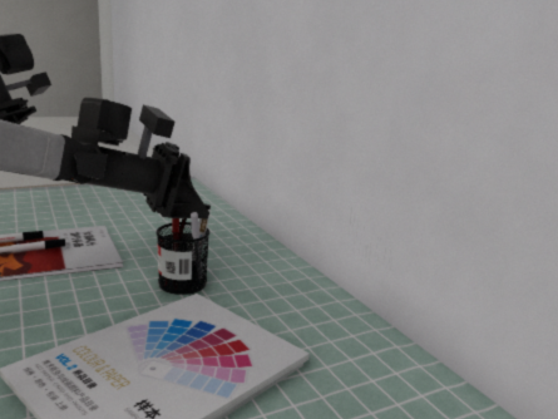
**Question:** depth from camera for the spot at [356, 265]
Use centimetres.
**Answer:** 80.8

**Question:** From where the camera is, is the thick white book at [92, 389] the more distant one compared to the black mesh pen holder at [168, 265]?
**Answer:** no

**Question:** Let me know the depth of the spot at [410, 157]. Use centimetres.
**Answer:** 67.7

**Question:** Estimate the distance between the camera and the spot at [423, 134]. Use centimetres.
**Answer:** 65.3

